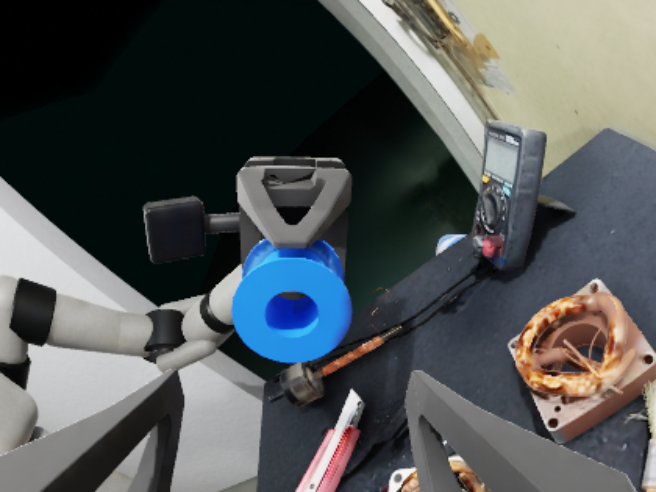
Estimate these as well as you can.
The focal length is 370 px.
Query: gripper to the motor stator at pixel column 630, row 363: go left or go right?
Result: Pretty sure it's right.
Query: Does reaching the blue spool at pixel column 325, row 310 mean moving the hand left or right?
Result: Right, as far as I can tell.
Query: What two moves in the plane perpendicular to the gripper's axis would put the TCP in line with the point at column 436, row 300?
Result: Aligning the claw with the point at column 436, row 300 in the tool frame takes 13.3 centimeters to the right and 8.8 centimeters down.
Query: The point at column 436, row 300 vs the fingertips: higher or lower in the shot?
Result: In the shot, the point at column 436, row 300 appears higher than the fingertips.
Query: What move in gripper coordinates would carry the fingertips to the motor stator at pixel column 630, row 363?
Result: It's 17.8 centimeters to the right, 2.1 centimeters down and 1.8 centimeters forward.
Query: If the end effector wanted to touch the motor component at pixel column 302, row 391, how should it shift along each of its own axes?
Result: In the end effector's own frame, reaching the motor component at pixel column 302, row 391 takes a move of 0.3 centimeters to the right, 17.7 centimeters down and 18.8 centimeters forward.
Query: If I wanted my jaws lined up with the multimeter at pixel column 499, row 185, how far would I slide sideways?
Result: Estimate: 16.4 centimeters to the right.
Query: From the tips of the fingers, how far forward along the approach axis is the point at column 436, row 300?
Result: The point at column 436, row 300: 21.1 centimeters.
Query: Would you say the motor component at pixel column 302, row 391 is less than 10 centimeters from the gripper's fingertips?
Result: nope
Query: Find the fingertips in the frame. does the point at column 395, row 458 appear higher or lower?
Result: The point at column 395, row 458 is lower in the frame.
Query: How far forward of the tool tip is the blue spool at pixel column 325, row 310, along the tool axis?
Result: Estimated 4.3 centimeters.
